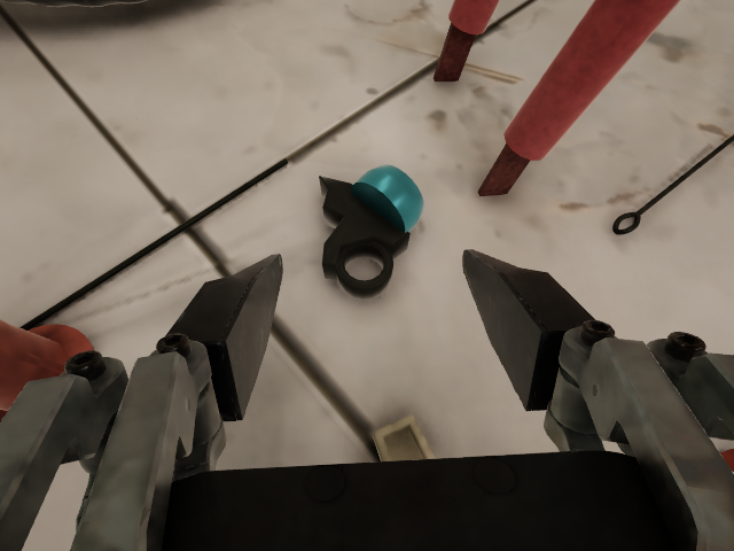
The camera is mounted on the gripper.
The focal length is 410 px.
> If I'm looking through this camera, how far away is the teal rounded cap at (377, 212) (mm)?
Estimated at 179mm.
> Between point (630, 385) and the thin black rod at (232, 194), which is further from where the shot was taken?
The thin black rod at (232, 194) is deeper.
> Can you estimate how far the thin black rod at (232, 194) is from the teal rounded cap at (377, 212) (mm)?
~75mm
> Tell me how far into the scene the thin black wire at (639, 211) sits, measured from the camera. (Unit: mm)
197mm or so.
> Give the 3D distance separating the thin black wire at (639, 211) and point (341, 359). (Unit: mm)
Looks like 160mm.
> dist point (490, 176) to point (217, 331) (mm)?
Around 152mm, point to point.
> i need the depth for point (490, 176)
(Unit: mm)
Its depth is about 190mm.
